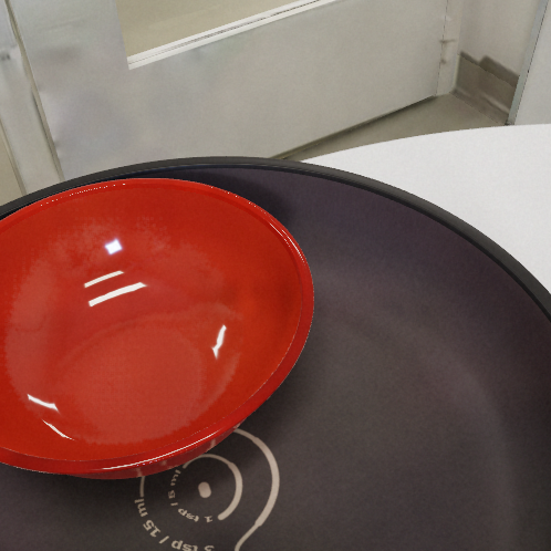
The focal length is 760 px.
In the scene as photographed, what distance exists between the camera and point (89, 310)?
0.38 m

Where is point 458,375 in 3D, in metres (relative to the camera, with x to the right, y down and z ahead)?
(0.083, 0.046, 0.342)

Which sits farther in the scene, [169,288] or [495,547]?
[169,288]

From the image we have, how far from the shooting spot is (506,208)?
0.44 meters

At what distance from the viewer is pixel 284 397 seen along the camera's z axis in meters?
0.34

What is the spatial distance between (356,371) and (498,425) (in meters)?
0.07

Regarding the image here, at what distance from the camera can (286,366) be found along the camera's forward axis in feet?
0.94

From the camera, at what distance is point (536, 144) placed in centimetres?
48.0

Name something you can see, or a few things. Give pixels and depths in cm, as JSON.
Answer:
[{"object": "red bowl", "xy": [102, 309], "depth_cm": 37.7}]

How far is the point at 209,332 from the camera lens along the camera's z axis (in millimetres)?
365

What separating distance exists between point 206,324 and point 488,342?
0.13 meters

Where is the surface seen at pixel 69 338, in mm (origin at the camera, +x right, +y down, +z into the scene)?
(-99, 30, 366)

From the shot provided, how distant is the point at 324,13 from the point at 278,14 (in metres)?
0.10

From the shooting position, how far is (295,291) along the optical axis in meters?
0.32

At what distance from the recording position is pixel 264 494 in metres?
0.31

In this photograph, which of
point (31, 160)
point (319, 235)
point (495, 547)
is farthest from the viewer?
point (31, 160)

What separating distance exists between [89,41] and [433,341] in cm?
108.6

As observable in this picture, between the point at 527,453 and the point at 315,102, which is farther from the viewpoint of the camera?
the point at 315,102
